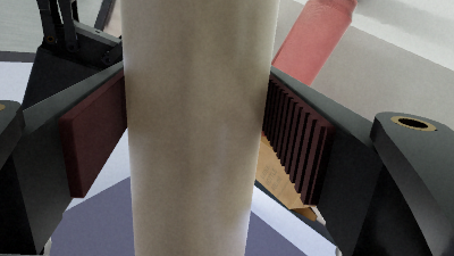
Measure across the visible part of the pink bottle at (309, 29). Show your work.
Real size ≈ 5.6 cm
Edges: (295, 21), (336, 45)
Apparent size = √((336 − 295)² + (45 − 21)²) = 48 px
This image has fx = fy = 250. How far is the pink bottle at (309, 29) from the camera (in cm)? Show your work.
Distance = focal length × real size / apparent size = 250 × 5.6 / 48 = 29.2 cm
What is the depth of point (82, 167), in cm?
5.9
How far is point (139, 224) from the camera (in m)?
0.106
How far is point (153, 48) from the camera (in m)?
0.074
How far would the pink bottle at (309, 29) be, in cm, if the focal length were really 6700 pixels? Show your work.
Distance = focal length × real size / apparent size = 6700 × 5.6 / 48 = 781.7 cm
